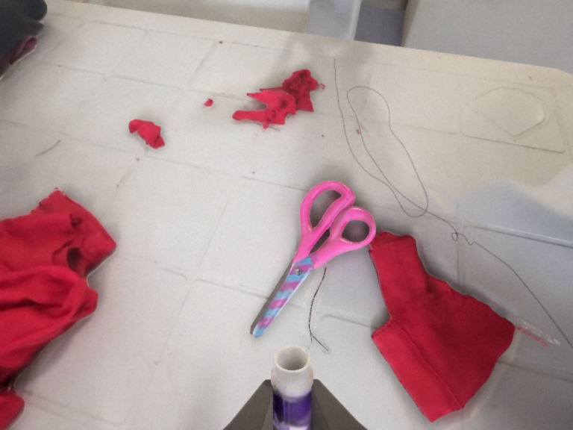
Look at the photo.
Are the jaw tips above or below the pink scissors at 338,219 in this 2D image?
below
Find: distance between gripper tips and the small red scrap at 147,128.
10.3 in
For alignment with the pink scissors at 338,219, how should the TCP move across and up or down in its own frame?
1.5 in to the right, 1.7 in up
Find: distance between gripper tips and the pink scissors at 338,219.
5.6 in
